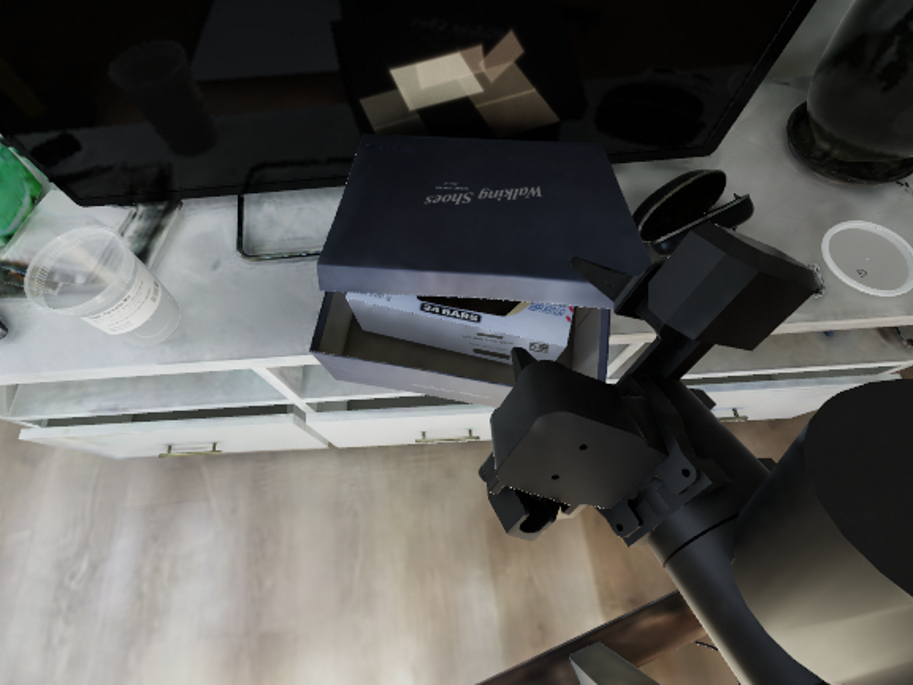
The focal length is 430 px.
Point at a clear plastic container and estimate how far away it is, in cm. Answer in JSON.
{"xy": [87, 287], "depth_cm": 55.9}
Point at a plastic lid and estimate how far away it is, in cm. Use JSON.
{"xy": [870, 254], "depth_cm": 58.8}
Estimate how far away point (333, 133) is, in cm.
56.4
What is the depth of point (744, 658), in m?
0.14
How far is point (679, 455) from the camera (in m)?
0.16
